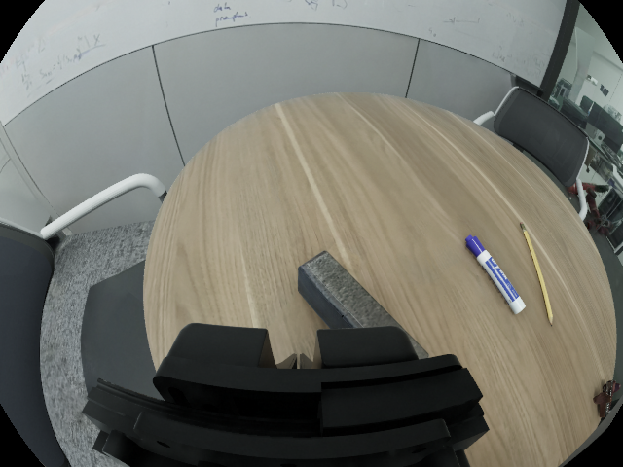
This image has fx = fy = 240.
Input: Please tell me the depth of the yellow pencil at (547, 303) as seen from the camera. Measure in centimeters. Number only.
Output: 21.7
Input: Can you estimate how far the yellow pencil at (547, 303) is from the blue marker at (510, 293) in centimeters? Number only.
Output: 9.2
Input: What's the range from the camera to the blue marker at (510, 293) in centimeters? Number only.
Output: 21.9
Input: From the camera, how far is the surface at (465, 52) in centimeters? Number only.
Output: 73.0
Input: How much is the distance from the surface at (66, 340) to the surface at (258, 102) in centimeters? Number only.
Output: 148.6
